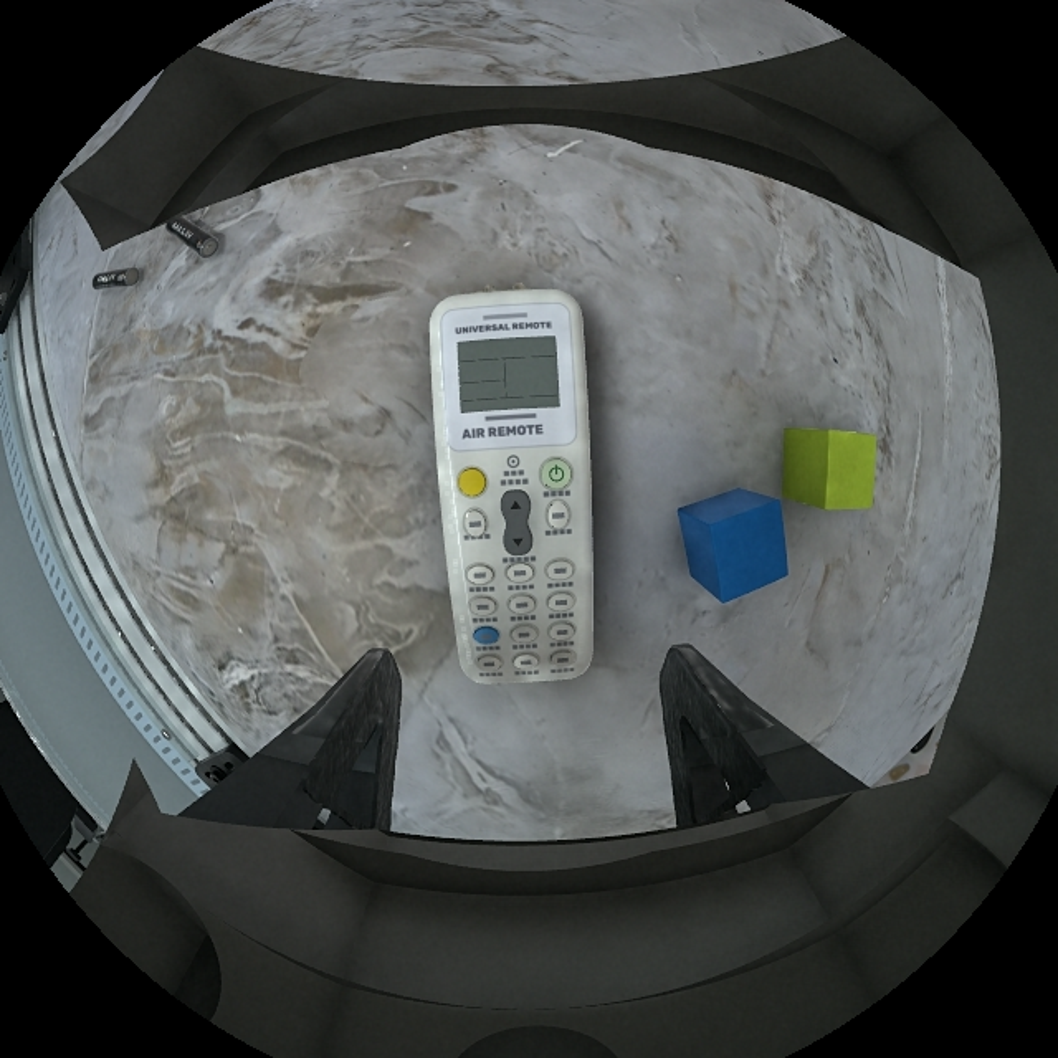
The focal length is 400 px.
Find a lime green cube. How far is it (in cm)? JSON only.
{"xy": [820, 462], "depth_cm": 12.1}
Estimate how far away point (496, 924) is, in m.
0.011
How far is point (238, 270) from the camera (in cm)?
11.8
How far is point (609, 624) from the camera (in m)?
0.159
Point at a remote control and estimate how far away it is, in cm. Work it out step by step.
Pixel: (523, 496)
Endpoints: (440, 487), (591, 478)
Size in pixels = √((591 - 440)² + (487 - 478)²) = 151 px
True size ≈ 4.6 cm
Distance from the camera = focal length · true size / size in pixels = 400 · 4.6 / 151 = 12.2 cm
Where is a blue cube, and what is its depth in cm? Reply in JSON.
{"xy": [728, 536], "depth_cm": 12.1}
